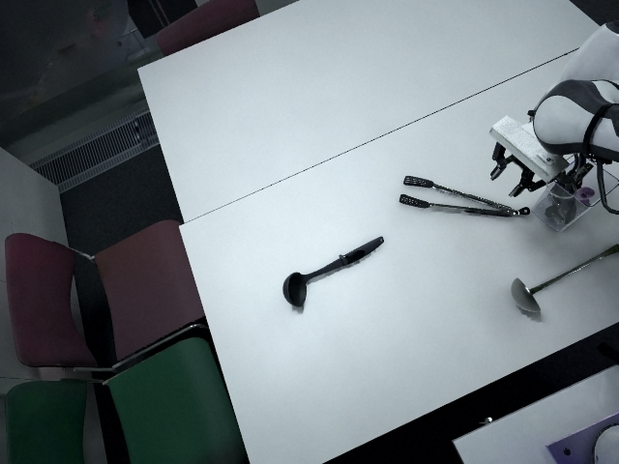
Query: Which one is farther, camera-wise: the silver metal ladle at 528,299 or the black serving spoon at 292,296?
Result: black serving spoon
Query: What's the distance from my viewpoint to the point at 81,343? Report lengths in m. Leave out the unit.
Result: 1.29
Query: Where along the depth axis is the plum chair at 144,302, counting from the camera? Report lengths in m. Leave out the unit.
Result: 1.42
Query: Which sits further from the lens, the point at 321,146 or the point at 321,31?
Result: point at 321,31
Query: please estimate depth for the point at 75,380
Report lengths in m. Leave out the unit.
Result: 1.23
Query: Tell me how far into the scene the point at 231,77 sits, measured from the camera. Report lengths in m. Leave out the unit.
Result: 1.42
